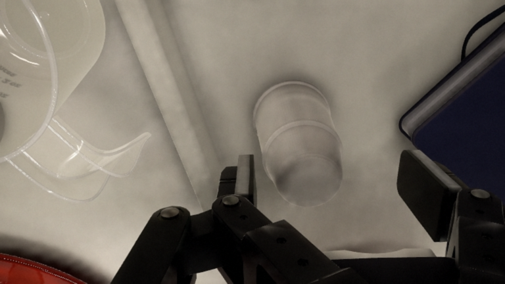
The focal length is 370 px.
As shown by the wrist cam, the gripper reaches the small white container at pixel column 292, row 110 in aim by moving up.
The tool-frame vertical offset from the gripper line to the spot at pixel column 297, row 58 comes out to 1.6 inches up.
In the wrist view, the vertical jog that puts the tool tip in line with the spot at pixel column 399, row 207 is 2.5 inches down.
To center on the small white container, the arm must translate left.
To line up with the spot at pixel column 114, row 128, the gripper must shift left.
The photo places the small white container at a depth of 7.1 inches.
For the fingertips to be even with the spot at pixel column 114, row 128, the arm must advance 2.4 inches.
